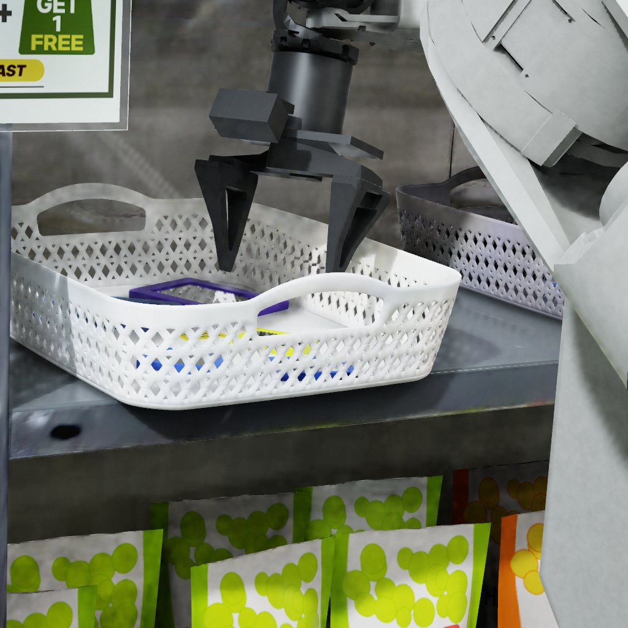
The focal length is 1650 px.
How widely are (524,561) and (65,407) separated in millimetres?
508

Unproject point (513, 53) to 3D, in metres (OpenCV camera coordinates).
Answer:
(0.069, -0.090, 0.573)

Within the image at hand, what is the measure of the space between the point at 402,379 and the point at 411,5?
0.848ft

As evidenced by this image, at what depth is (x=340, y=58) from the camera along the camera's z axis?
1.139 metres

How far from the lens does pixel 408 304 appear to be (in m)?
1.067

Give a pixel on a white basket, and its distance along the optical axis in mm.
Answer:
(121, 375), 1005 mm

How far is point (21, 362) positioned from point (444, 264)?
17.31 inches

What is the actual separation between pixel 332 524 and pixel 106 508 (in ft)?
0.690

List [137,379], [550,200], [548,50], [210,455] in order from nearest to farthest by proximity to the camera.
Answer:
[548,50], [550,200], [137,379], [210,455]

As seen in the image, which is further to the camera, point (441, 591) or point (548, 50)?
point (441, 591)

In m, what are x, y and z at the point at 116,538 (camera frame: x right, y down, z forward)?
(-0.152, 0.173, 1.273)

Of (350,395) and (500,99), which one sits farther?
(350,395)

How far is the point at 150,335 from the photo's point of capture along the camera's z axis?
0.982 m

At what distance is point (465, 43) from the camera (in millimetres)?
584

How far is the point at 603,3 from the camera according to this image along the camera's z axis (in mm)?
540

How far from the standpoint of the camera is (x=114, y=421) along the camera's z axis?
102.7cm

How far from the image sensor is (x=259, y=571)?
1250 mm

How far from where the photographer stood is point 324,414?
1098 millimetres
